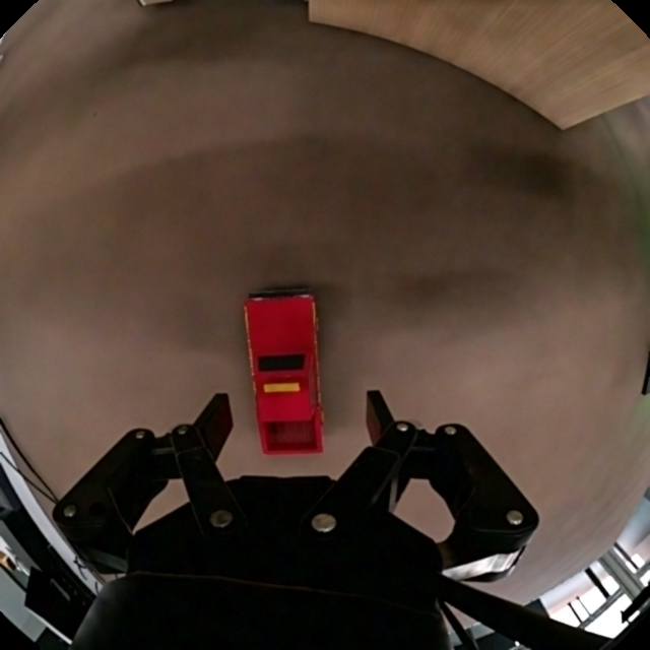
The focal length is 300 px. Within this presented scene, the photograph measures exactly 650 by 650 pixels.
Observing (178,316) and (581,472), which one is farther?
(581,472)

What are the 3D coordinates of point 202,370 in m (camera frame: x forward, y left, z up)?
(0.217, 0.095, -0.035)

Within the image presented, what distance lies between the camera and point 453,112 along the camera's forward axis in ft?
0.597

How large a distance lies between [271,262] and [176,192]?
0.093m

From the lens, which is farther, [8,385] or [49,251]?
[8,385]

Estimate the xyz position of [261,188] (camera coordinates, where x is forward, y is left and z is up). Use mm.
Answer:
(192, 45, 96)

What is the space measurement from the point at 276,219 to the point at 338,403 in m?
0.144

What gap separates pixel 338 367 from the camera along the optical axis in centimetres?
22.0

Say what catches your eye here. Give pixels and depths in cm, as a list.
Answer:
- red toy car (274, 367): 17.9 cm

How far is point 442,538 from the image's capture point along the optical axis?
0.271 meters

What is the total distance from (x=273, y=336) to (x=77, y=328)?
0.192m

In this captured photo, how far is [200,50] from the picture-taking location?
0.161 m

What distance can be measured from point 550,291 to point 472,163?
0.437 feet

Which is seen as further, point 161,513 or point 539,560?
point 539,560

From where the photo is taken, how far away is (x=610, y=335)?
228 millimetres

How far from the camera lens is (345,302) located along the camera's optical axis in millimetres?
210

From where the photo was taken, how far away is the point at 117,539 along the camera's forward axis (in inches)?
2.20

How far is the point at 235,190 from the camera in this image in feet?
0.627
